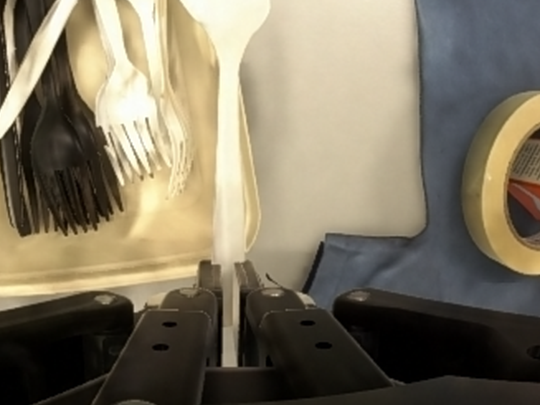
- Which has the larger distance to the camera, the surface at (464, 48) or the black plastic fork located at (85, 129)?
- the surface at (464, 48)
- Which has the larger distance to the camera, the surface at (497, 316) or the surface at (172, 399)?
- the surface at (497, 316)
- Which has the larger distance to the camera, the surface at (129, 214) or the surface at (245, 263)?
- the surface at (129, 214)
